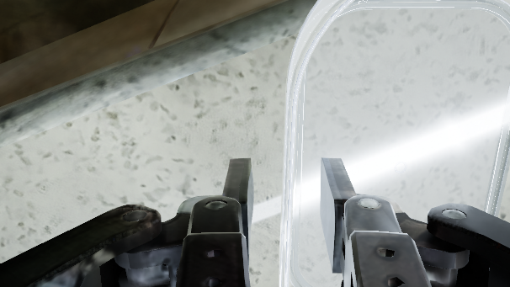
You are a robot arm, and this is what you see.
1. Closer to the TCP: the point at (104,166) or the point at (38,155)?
the point at (104,166)
